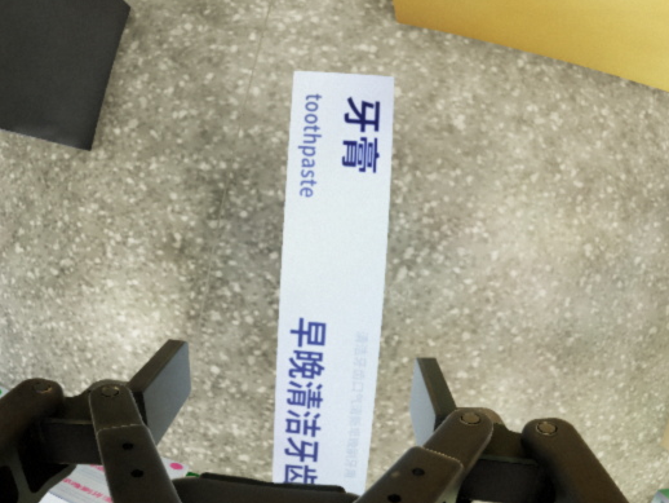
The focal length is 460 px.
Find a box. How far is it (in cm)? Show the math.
Position in the image: (319, 363)
Edges: (280, 279), (383, 285)
Size in the image = √((383 - 280)² + (285 - 279)²) = 103 px
Real size ≈ 4.9 cm
Distance from the camera = focal length · real size / size in the image = 460 · 4.9 / 103 = 21.9 cm
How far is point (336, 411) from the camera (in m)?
0.21
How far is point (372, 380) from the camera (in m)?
0.21
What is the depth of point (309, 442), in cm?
21.0
